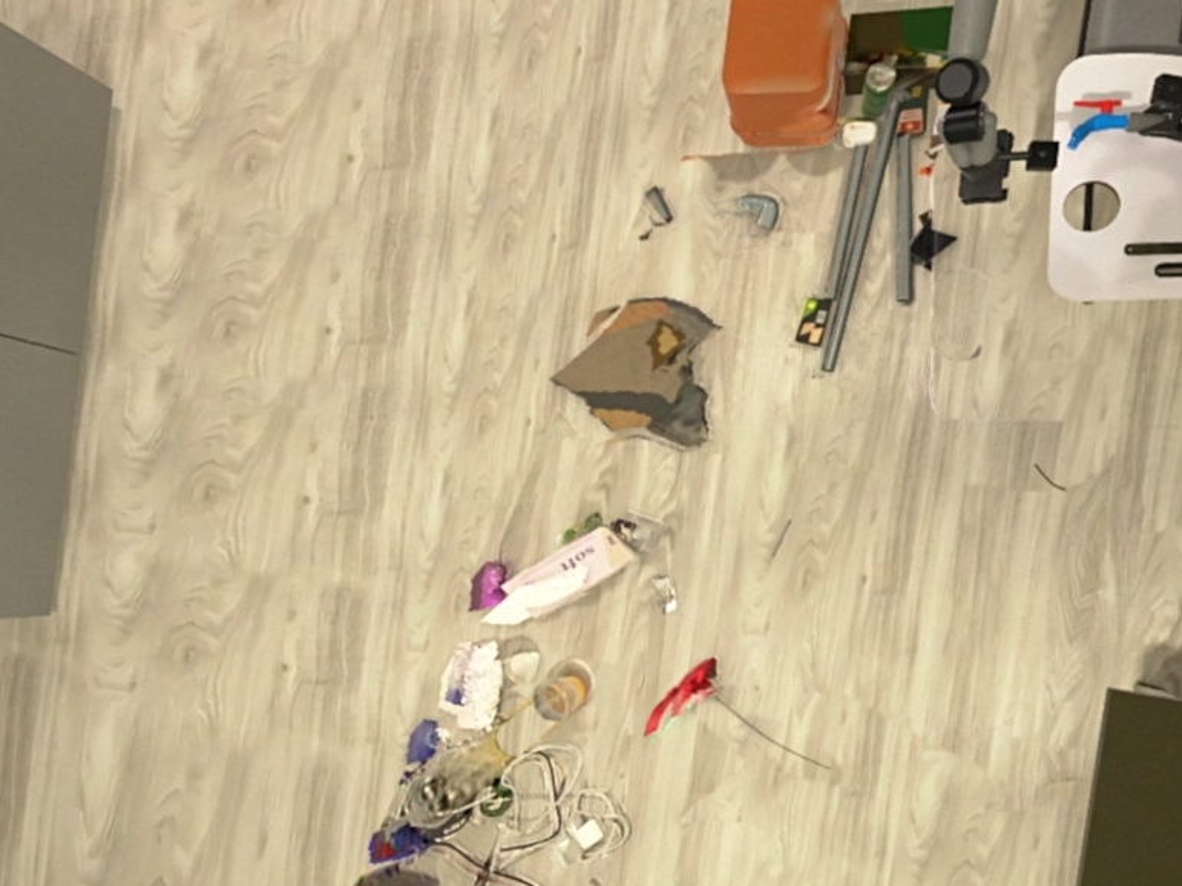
Judging by the image, how wide do you think the crumpled tissues at column 471, row 704 is?
1. 0.09 m
2. 0.15 m
2. 0.15 m

If I'm looking through this camera, how far away is the orange tub?
1. 3.44 m
2. 5.98 m
3. 1.98 m
3. 1.98 m

From the crumpled tissues at column 471, row 704, how far is the orange tub at column 784, row 66?
1. 0.75 m
2. 1.46 m
2. 1.46 m

